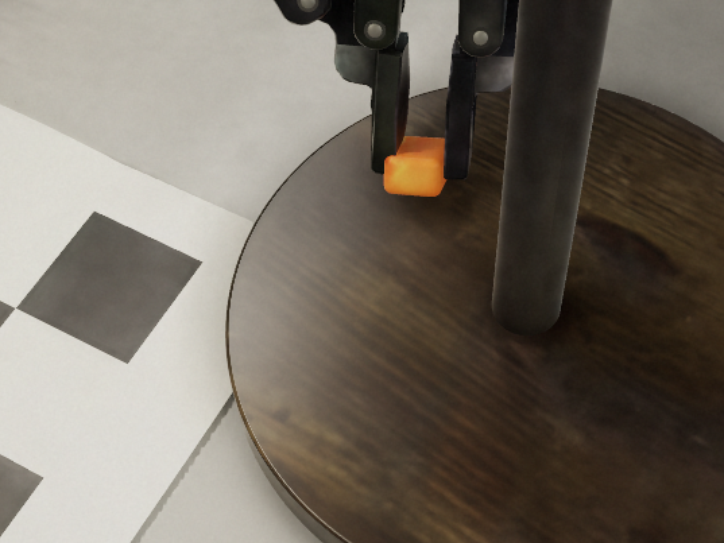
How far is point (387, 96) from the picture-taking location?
0.386 meters

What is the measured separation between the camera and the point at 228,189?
1.435 ft

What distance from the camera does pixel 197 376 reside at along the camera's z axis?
39.9 centimetres

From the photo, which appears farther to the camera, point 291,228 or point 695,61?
point 695,61

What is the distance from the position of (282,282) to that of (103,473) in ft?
0.239

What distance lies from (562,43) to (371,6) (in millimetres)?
96

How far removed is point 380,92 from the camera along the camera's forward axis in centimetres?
38.6

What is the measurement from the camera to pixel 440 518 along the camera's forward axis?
1.173ft

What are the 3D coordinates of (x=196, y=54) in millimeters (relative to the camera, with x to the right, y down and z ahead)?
(-55, -73, 469)

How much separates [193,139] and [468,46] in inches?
4.46

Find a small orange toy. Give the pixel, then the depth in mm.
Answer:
(424, 170), 393 mm

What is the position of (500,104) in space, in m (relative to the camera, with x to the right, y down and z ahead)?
(0.043, -0.051, 0.432)

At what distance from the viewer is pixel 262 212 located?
1.352 feet

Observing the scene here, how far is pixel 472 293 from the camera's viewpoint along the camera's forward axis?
394mm

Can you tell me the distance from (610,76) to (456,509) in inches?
6.65

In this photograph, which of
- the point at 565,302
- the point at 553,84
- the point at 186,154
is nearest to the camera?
the point at 553,84

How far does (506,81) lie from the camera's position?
0.383m

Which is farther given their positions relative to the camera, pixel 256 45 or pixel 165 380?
pixel 256 45
